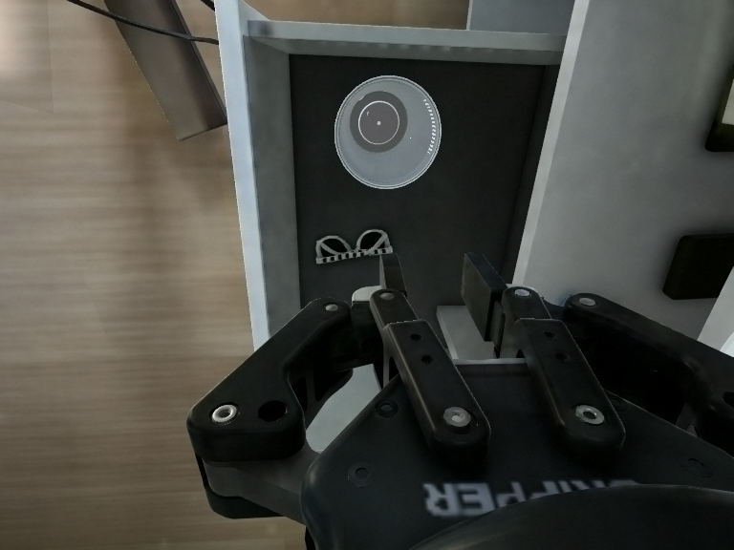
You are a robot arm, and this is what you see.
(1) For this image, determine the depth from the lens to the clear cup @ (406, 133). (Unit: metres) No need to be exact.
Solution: 0.55 metres
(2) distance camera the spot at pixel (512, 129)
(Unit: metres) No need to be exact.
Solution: 0.56 metres
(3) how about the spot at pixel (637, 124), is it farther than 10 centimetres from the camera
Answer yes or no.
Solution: yes
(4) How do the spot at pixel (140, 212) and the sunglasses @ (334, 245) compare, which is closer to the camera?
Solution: the sunglasses @ (334, 245)
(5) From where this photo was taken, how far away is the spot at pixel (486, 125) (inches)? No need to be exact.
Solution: 22 inches
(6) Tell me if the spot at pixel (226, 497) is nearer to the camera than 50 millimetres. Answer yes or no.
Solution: no
